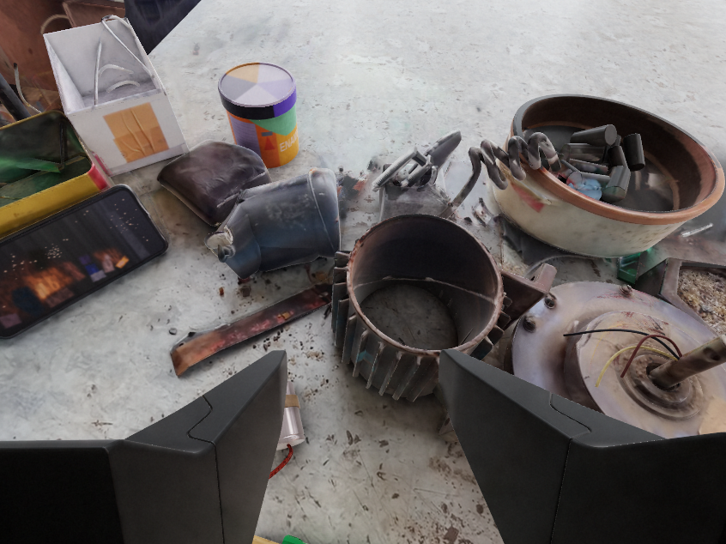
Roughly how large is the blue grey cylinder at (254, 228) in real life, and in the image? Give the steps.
Actual size: about 12.8 cm
Edge pixels: (204, 241), (337, 209)
Apparent size = sqrt((337 - 204)^2 + (241 - 209)^2) = 137 px
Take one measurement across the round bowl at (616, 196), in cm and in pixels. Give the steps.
Actual size: about 22.1 cm
Edge pixels: (479, 146), (710, 207)
Apparent size = sqrt((710 - 479)^2 + (207 - 146)^2) = 239 px
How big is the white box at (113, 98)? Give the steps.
Actual size: about 21.5 cm
Edge pixels: (85, 25), (150, 191)
Apparent size = sqrt((150 - 85)^2 + (191 - 25)^2) = 178 px
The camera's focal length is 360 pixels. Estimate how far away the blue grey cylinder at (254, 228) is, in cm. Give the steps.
Distance = focal length * actual size / apparent size = 360 * 12.8 / 137 = 33.6 cm
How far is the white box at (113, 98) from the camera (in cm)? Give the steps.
Distance = focal length * actual size / apparent size = 360 * 21.5 / 178 = 43.5 cm
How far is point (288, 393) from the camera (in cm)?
30.5
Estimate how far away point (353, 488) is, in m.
0.292
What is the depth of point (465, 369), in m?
0.089
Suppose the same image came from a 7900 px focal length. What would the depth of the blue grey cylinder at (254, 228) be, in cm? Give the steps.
Distance = focal length * actual size / apparent size = 7900 * 12.8 / 137 = 738.1 cm
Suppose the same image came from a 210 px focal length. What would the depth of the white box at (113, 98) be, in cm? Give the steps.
Distance = focal length * actual size / apparent size = 210 * 21.5 / 178 = 25.4 cm
